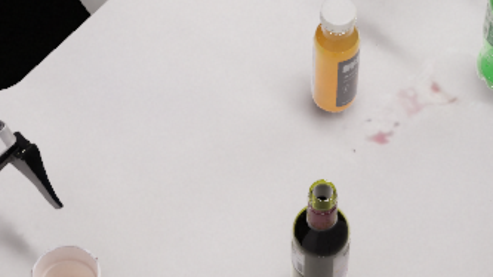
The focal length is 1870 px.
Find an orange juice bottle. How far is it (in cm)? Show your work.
Position in the image: (330, 58)
Edge pixels: (312, 63), (359, 66)
Span in pixels = sqrt((359 - 312)^2 + (66 - 63)^2) = 47 px
True span: about 5.3 cm
Distance = focal length * true span / span in pixels = 1870 * 5.3 / 47 = 210.9 cm
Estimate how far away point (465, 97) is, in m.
2.182
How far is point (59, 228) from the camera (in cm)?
207.3
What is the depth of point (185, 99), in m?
2.165
